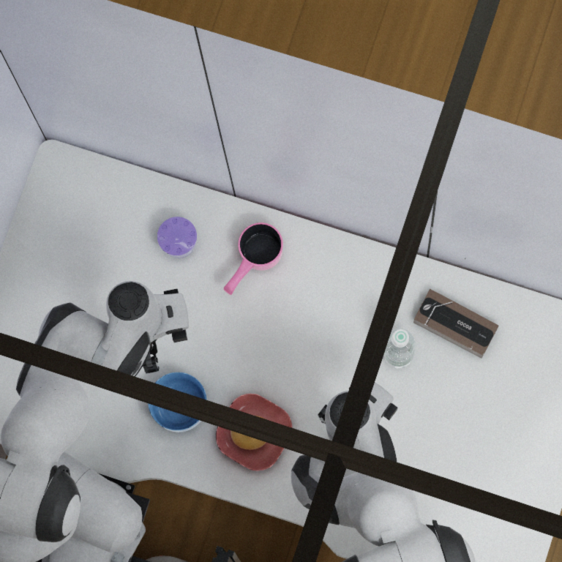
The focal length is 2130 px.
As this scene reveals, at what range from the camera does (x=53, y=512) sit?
329.3cm

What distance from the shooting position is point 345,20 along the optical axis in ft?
16.515

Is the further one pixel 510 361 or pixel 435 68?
pixel 435 68

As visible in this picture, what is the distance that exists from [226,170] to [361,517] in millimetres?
943

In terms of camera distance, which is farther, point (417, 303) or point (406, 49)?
point (406, 49)

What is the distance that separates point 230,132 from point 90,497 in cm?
68.2

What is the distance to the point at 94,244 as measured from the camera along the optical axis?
416.5cm

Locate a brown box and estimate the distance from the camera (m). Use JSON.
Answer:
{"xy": [457, 320], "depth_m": 4.070}

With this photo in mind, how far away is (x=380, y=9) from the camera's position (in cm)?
503.6

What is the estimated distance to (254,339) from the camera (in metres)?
4.112

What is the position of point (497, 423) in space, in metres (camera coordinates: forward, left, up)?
(4.059, -0.411, -0.271)

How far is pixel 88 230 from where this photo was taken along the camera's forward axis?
4.171 metres

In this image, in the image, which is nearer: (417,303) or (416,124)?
(416,124)

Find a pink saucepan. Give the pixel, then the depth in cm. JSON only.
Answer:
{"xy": [264, 246], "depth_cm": 414.8}

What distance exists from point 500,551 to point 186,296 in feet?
2.544

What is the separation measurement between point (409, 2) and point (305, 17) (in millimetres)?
248

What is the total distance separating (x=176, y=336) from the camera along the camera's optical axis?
3764 millimetres

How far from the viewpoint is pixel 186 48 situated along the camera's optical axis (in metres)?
3.344

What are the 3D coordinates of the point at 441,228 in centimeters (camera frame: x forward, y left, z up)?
(391.5, -29.5, 9.6)
